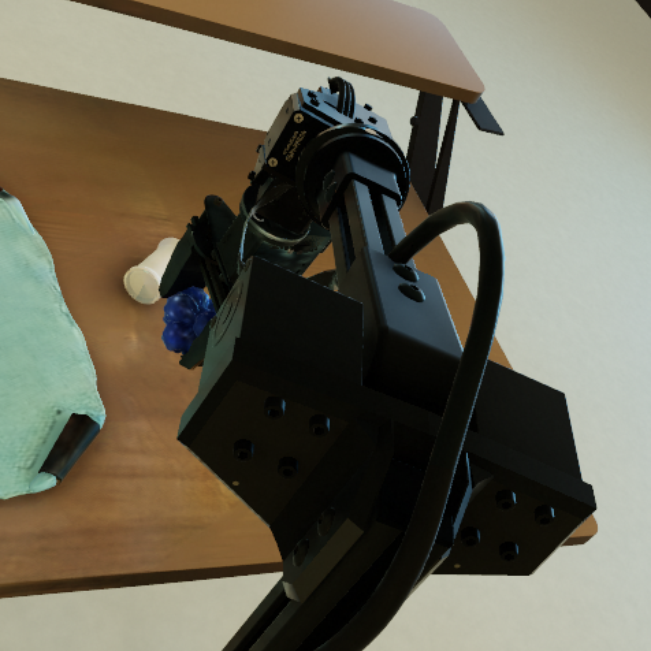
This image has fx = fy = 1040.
Judging from the image, how far is the spot at (x=349, y=498) from the spot at (x=226, y=443)?
A: 33 millimetres B: 15 millimetres
A
Quick one: depth of the spot at (x=33, y=441)?
A: 614 millimetres B: 1304 millimetres
A
Quick one: depth of the spot at (x=226, y=443)?
A: 254 millimetres B: 450 millimetres
A
The spot at (x=502, y=547) is how far from the camera?
A: 161 millimetres B: 273 millimetres
B
Along the viewing direction, how far away is the spot at (x=349, y=498)?
A: 1358 millimetres B: 769 millimetres C: 435 millimetres D: 246 millimetres
D
Is the spot at (x=311, y=47) farther from the camera than the spot at (x=188, y=238), or is it the other way around?
A: the spot at (x=188, y=238) B: the spot at (x=311, y=47)
B
Tell me how far into the scene the spot at (x=252, y=503) sits, measured from the camera.
A: 411 millimetres B: 174 millimetres C: 632 millimetres D: 267 millimetres
D
